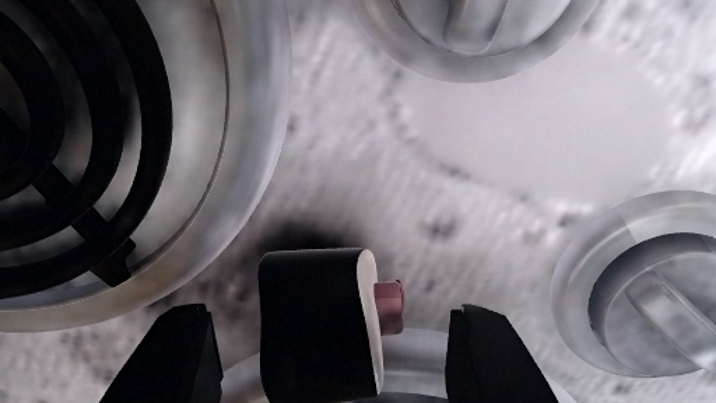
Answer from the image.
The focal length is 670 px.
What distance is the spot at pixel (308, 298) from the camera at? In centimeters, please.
13.8 cm
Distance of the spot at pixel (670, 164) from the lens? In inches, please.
6.1 in
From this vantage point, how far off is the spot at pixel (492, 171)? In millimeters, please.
155 mm
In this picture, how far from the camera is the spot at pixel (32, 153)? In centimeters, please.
13.3 cm
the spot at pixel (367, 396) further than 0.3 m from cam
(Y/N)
N
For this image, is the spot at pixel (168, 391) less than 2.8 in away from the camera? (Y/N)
N
